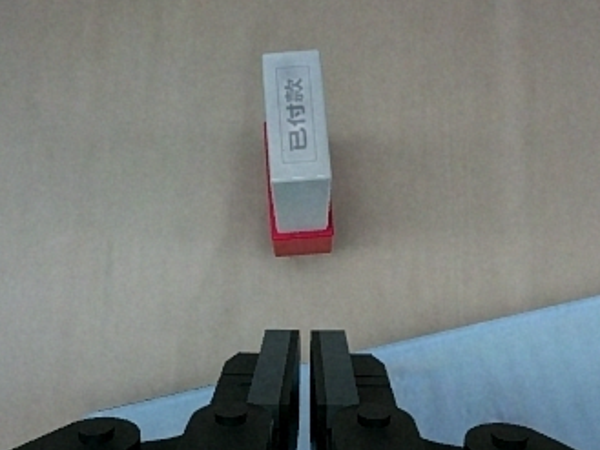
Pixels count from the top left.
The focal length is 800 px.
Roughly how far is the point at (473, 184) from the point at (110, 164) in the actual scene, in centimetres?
11.9
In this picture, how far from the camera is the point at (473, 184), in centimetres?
26.0
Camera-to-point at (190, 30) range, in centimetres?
27.7
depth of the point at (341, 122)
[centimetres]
26.6
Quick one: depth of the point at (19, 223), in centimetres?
25.8
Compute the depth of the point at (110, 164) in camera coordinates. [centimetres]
26.3
